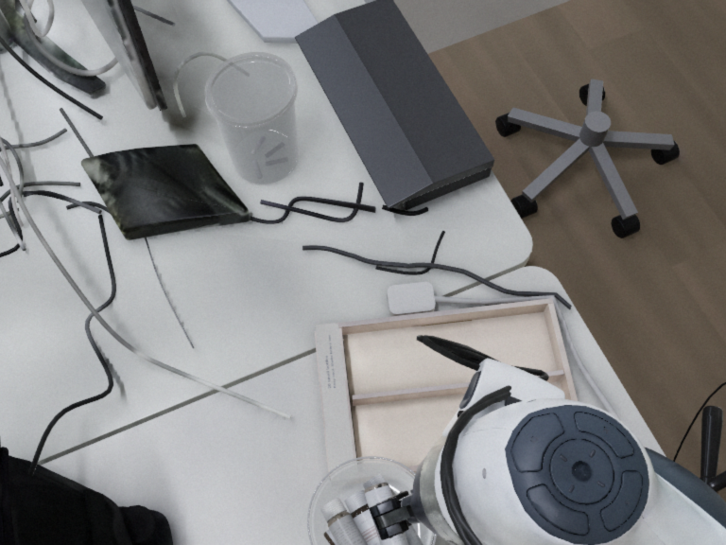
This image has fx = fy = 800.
**Question:** In the actual world, the white cylinder at (348, 536) is how far from the dark grey slab at (358, 79)?
**Answer:** approx. 23.4 inches

**Question:** In the actual world, the spot at pixel (328, 451) is how far from the spot at pixel (566, 167)?
**Answer:** approx. 44.6 inches

**Question:** In the actual world, the spot at pixel (715, 371) is how far from the spot at pixel (85, 230)?
**Answer:** approx. 51.1 inches

**Question:** In the actual world, the spot at pixel (278, 403) is how far from the spot at pixel (566, 474)?
**Answer:** approx. 21.9 inches

**Question:** Which object, the spot at pixel (618, 6) or the dark grey slab at (358, 79), has more distance to the camera?
**Answer:** the spot at pixel (618, 6)

**Question:** What is the distance between the camera and the white cylinder at (348, 536)?
**Answer:** approx. 28.4 inches

**Question:** Tell me the distance from the viewpoint to the spot at pixel (715, 371).
**Answer:** approx. 66.0 inches

**Question:** What depth would a depth sensor at the camera report for the spot at pixel (566, 167)?
**Answer:** approx. 70.4 inches

